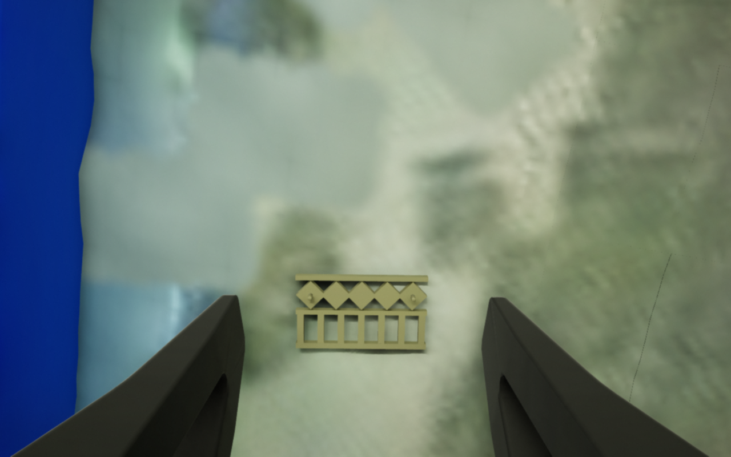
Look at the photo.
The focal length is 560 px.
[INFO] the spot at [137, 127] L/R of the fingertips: left
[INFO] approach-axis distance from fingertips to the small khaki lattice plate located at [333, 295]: 0.9cm
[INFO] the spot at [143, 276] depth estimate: 12.1cm
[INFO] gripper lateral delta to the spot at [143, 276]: 4.7cm left
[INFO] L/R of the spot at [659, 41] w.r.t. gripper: right
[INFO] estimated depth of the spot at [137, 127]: 11.5cm
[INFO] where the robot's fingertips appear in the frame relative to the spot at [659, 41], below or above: below
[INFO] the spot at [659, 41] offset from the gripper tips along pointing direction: 3.4cm
